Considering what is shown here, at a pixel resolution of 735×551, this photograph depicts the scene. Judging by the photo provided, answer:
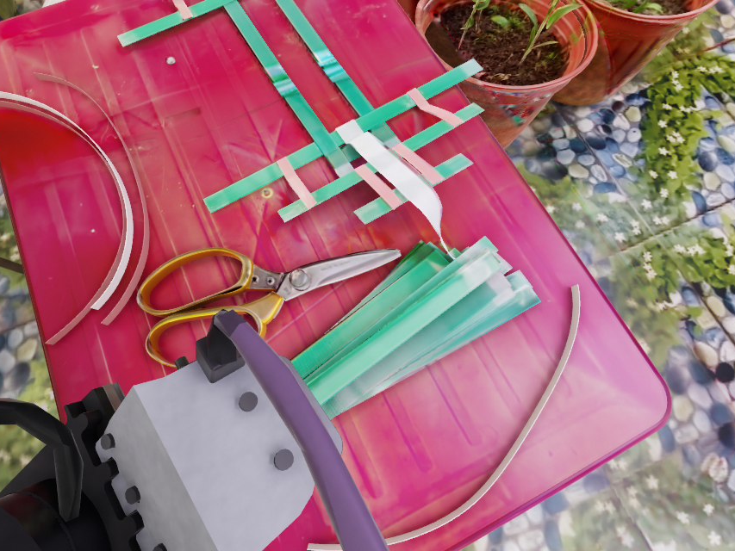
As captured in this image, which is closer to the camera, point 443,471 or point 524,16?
point 443,471

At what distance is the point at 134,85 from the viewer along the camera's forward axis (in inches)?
13.82

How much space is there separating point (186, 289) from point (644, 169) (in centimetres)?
111.7

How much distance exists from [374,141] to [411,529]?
0.311 metres

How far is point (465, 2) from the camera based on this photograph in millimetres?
821

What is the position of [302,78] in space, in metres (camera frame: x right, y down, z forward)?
(-0.068, -0.203, 0.367)

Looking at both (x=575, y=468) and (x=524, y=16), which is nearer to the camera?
(x=575, y=468)

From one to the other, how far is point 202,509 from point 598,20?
3.366 feet

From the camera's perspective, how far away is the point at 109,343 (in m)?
0.282

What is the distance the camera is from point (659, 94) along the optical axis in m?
1.024

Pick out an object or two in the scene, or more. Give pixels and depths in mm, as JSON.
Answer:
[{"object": "green strip", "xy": [380, 306], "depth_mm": 287}, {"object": "brown handled scissors", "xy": [299, 275], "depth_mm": 291}, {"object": "white strip", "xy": [572, 330], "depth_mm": 299}]

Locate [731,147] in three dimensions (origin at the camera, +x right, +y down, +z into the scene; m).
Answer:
(0.937, -0.331, 0.984)

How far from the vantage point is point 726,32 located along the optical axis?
109.5 cm

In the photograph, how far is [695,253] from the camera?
0.895 metres

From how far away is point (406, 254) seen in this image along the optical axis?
0.318m

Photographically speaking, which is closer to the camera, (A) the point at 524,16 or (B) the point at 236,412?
(B) the point at 236,412

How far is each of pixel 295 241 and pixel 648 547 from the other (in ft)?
2.945

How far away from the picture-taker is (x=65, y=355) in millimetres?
278
